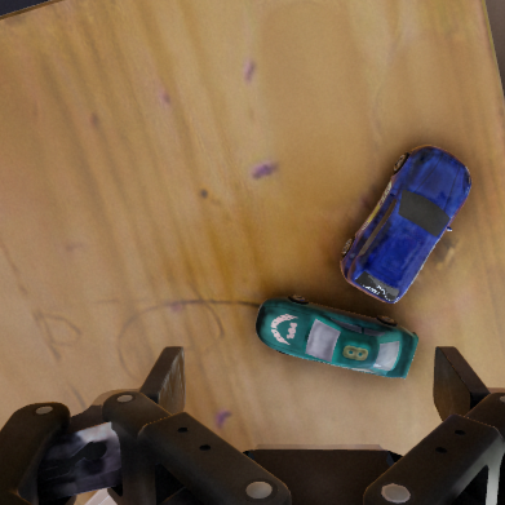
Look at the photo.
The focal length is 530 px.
(1) Which is in closer range of the fingertips, the blue toy car at pixel (402, 213) or the teal toy car at pixel (280, 327)?
Solution: the teal toy car
(2) The spot at pixel (331, 124) — how far ahead of the fingertips along the approach axis in centimeters?
Solution: around 4.3 cm
(3) Work out how the tool tip must move in its own frame to touch the spot at pixel (244, 169). I need it in centimeters.
Solution: 2.6 cm left, 6.8 cm up, 4.1 cm forward
(4) Would you say the spot at pixel (331, 124) is left or right of the gripper?
Solution: right
(5) In this wrist-cam shot, should you move up or down to point straight at the spot at pixel (331, 124)?
Solution: up
